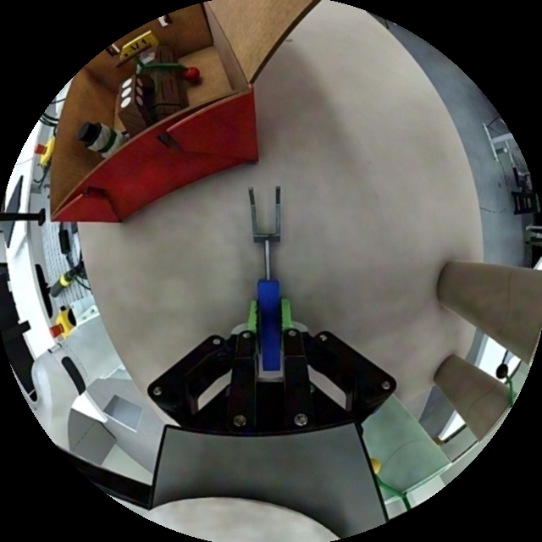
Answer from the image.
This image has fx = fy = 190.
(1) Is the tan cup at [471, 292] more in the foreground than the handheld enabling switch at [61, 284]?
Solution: yep
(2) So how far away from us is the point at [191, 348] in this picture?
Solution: About 7.6 in.
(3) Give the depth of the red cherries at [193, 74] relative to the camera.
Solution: I'd say 4.6 in.
